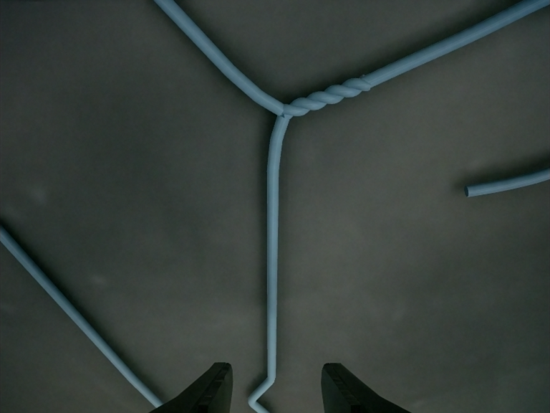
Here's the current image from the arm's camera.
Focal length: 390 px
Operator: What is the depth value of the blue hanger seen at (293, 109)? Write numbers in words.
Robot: one hundred fourteen millimetres
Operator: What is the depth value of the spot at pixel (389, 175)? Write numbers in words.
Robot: one hundred thirty-four millimetres
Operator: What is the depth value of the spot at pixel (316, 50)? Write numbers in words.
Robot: one hundred thirteen millimetres
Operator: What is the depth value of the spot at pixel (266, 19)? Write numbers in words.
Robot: one hundred eight millimetres
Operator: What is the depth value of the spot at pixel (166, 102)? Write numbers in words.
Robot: one hundred twenty-one millimetres
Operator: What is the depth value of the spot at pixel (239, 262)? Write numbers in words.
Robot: one hundred fifty-five millimetres
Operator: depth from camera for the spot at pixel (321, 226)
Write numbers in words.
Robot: one hundred forty-five millimetres
